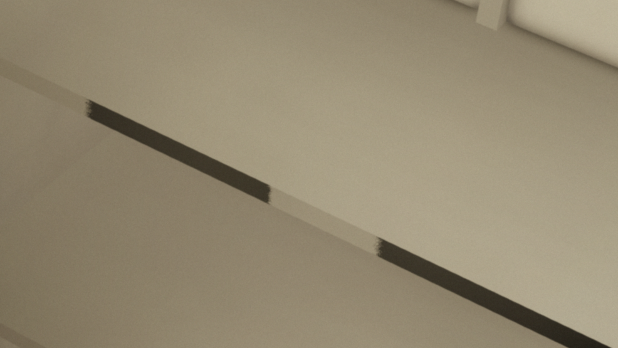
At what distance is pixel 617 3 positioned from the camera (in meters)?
1.46

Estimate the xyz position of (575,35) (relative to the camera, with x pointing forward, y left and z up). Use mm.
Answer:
(1498, -224, 116)

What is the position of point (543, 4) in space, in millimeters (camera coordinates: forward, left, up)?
(1498, -197, 143)

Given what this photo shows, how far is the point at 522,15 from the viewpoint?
151.6 centimetres

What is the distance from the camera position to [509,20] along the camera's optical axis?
152.6cm

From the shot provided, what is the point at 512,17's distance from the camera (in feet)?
5.00

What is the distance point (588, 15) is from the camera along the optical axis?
1.48 metres

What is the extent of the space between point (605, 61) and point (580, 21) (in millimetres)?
41

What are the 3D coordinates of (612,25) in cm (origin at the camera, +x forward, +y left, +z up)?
(147.3, -25.1, 12.3)

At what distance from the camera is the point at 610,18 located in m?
1.47

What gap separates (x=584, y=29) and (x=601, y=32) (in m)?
0.01

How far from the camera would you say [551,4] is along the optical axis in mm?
1494

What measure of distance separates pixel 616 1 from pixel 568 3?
0.144 ft

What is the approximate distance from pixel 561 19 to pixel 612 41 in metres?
0.05

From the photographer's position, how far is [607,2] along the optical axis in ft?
4.80

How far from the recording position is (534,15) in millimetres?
1509

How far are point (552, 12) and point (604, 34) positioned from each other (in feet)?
0.16
